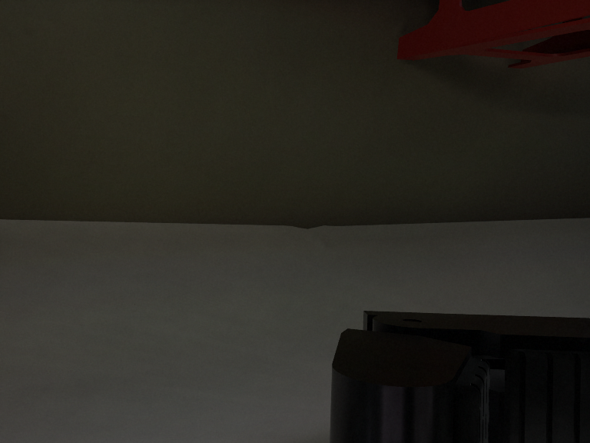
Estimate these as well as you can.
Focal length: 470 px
Q1. Compare the depth of point (368, 83) and point (16, 257); which is closer to the camera?
A1. Point (16, 257)

Q2. Distance of point (531, 99) relative to point (368, 83) in inches?
A2. Around 19.4 in

Q3. I want the depth gap: how far behind point (401, 43) is point (531, 99) in inches?
A3. Around 7.8 in

Q4. What's the z-distance of point (478, 20) from the camera in inches?
A4. Around 33.8 in

Q5. Depth of point (424, 149) from the viewer in inches?
A5. Around 45.4 in

